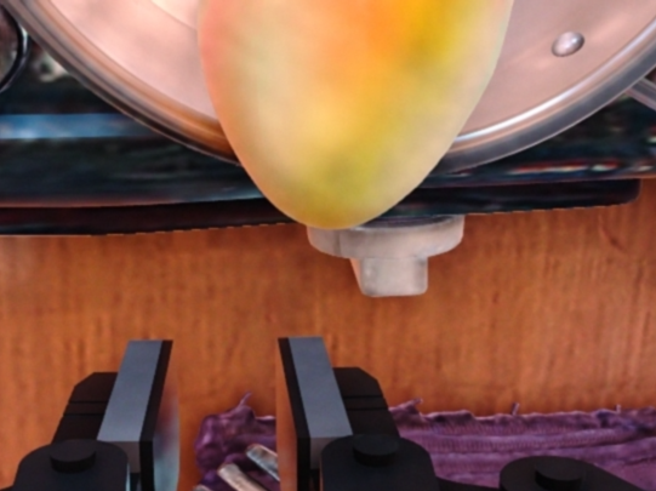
Do we move right or left to line up with the spot at pixel 602,141?
Right.
Do we move right or left to line up with the spot at pixel 497,429?
Right.
From the fingertips, how far forward (along the gripper axis) is the spot at pixel 497,429 in centimetres? Round it.
5 cm.
how far forward along the gripper's axis is the spot at pixel 228,478 relative to the finger tips
(in centimetres) Round it.
3 cm.
alignment move for the spot at pixel 228,478 in centimetres? Round it.
Right: 0 cm, down: 3 cm.
Suppose you drive the end effector forward by 2.6 cm. Would you still come up short of the spot at pixel 602,141? (yes/no)
No.
To get the spot at pixel 602,141 straight ahead of the gripper, up or down in its camera view?
Up.
